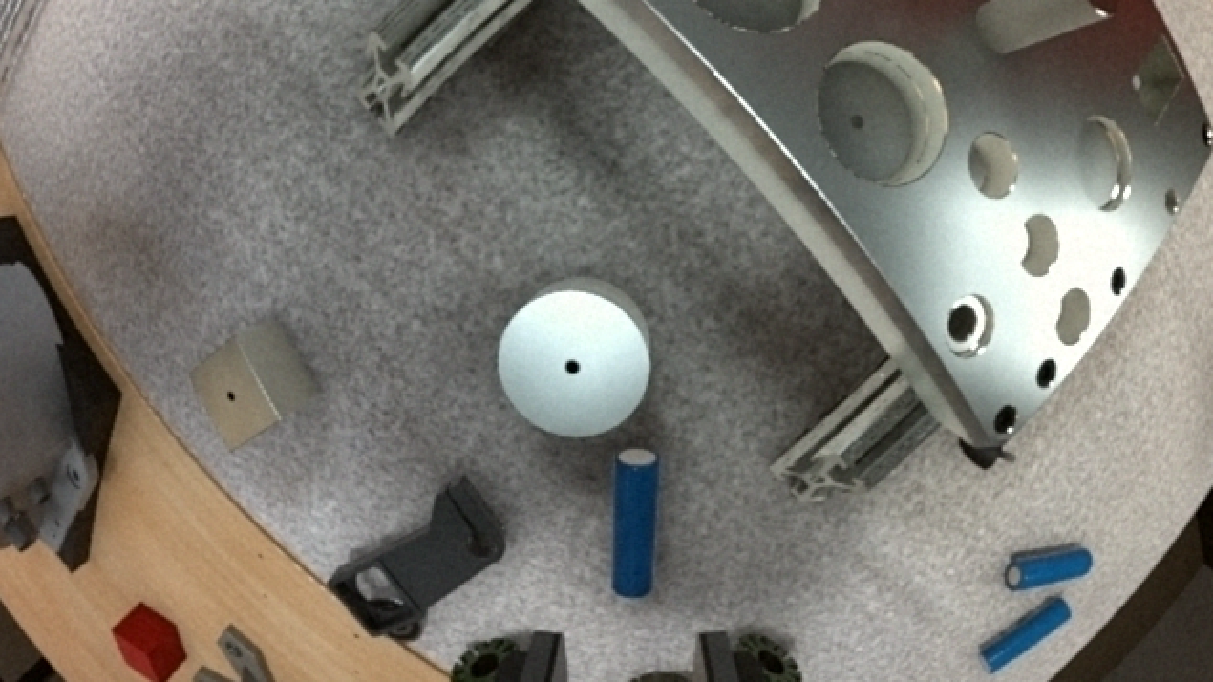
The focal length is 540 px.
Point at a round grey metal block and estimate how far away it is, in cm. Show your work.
Pixel: (564, 341)
Edges: (574, 277), (574, 437)
Apparent size = 437 - 277 = 160 px
Physical size ≈ 5.3 cm
Depth = focal length * physical size / apparent size = 540 * 5.3 / 160 = 17.9 cm
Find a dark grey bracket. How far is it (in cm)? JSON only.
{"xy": [465, 512], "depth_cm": 20.0}
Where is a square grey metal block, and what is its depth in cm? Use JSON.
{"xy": [230, 394], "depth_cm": 17.1}
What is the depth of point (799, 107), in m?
0.122
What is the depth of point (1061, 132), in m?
0.123
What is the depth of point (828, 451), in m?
0.184
